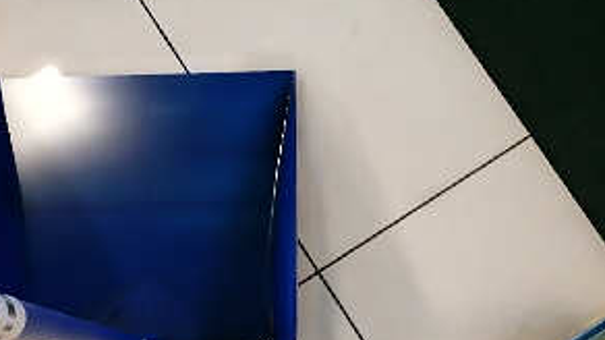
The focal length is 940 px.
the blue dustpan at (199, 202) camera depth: 844 mm
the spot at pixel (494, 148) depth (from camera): 862 mm
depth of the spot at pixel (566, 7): 891 mm
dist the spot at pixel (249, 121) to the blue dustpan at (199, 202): 87 mm
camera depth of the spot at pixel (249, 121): 861 mm
